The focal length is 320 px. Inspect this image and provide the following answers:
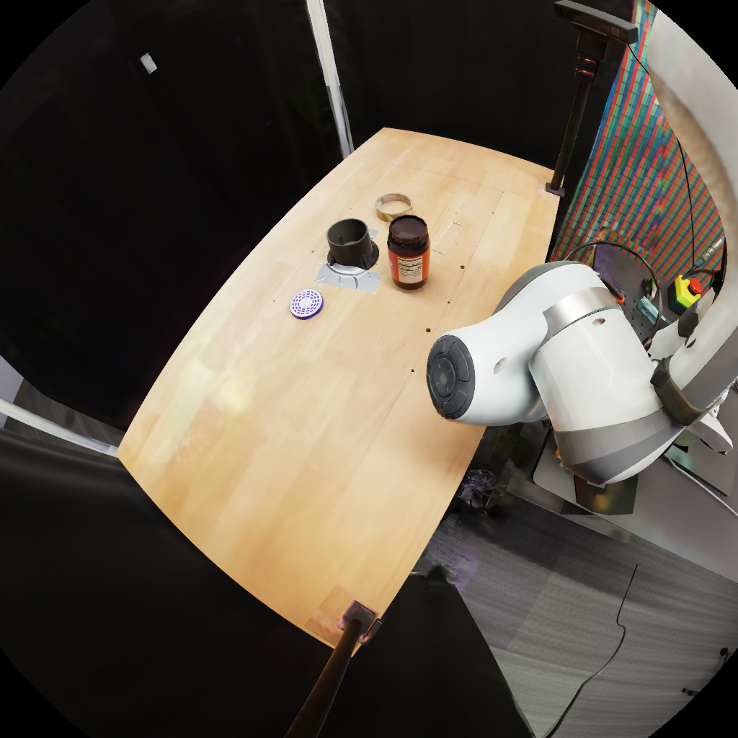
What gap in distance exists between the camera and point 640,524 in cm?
35.8

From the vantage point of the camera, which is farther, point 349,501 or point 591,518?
point 591,518

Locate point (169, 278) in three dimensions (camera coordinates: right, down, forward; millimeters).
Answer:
(-543, -247, 728)

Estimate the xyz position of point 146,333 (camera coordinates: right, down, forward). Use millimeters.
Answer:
(-626, -100, 743)

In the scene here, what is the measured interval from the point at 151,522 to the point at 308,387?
41.4cm

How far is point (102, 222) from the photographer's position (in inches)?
18.67

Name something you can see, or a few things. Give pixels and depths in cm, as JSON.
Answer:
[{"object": "cylindrical food container", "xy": [412, 243], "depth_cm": 45.7}]

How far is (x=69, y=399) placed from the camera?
1.875ft

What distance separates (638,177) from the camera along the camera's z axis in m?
0.673

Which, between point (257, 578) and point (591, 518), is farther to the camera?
point (591, 518)

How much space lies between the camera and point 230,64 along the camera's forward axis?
507 millimetres

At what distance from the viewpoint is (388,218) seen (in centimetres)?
63.0

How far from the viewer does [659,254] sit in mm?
835

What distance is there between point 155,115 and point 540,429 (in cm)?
167.8

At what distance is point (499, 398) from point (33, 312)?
32.87 inches

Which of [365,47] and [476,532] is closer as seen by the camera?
[365,47]

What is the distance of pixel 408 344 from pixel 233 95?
83.4cm

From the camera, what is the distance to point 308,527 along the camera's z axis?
16.71 inches
